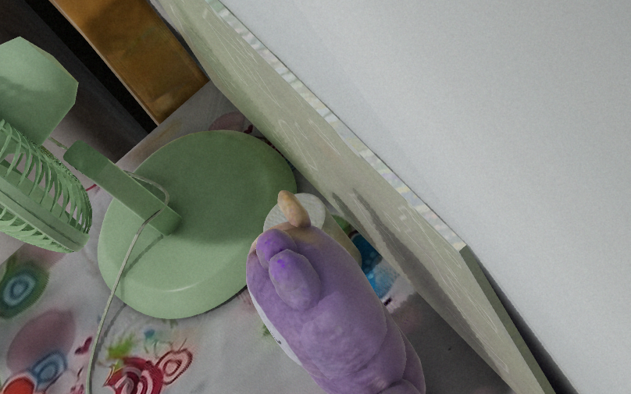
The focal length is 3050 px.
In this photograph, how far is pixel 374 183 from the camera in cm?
222.8

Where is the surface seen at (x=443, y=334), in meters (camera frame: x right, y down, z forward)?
(0.103, 0.110, 2.440)

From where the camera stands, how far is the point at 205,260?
255.9 cm

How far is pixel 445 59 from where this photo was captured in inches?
49.93

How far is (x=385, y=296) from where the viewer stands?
2.487m

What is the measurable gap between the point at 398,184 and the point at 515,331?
0.447 feet

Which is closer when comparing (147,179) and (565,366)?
(565,366)

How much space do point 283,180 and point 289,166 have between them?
23mm

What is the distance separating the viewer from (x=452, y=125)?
1.483 meters

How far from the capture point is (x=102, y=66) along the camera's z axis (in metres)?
3.863

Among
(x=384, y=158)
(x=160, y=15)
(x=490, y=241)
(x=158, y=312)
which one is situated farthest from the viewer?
(x=160, y=15)

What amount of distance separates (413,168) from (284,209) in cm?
30.8

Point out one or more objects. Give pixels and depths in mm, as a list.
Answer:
- thin rectangular board (408,225): 2228 mm
- purple plush toy (375,352): 2297 mm

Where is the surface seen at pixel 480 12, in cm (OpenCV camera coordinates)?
(5.6, -6.2, 103.2)

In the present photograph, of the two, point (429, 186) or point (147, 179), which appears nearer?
point (429, 186)

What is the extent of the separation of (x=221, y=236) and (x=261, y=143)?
0.107 metres

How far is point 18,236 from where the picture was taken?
2.420 metres

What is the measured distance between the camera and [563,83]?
973 mm
